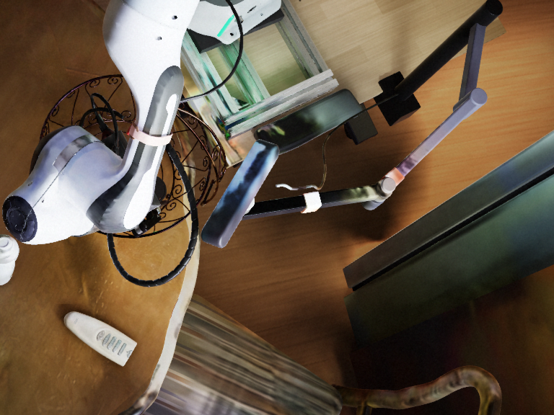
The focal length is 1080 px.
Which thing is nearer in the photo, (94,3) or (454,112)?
(454,112)

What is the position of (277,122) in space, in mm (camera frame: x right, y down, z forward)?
(1, -168, 2124)

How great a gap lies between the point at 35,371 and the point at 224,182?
1126 mm

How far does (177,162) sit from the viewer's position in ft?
5.027

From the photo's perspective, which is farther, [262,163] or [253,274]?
[253,274]

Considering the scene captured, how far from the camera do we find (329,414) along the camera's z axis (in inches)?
90.94

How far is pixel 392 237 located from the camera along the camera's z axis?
2561mm

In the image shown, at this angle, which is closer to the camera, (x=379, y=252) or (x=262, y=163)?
(x=262, y=163)

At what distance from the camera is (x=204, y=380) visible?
2.230 meters

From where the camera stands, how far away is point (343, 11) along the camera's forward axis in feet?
7.471

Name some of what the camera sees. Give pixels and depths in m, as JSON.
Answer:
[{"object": "dark wire basket", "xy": [221, 175], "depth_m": 1.827}, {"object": "white remote control", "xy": [117, 340], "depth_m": 1.889}]

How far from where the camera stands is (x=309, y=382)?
231.1 cm

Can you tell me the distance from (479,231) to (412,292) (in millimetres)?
366

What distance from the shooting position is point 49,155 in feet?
5.040

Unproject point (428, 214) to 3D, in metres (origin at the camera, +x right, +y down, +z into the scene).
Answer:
(0.334, 0.015, 2.381)

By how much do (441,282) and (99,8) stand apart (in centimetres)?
94.3

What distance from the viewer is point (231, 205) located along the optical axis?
1513 millimetres

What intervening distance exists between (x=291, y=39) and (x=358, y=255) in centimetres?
91.4
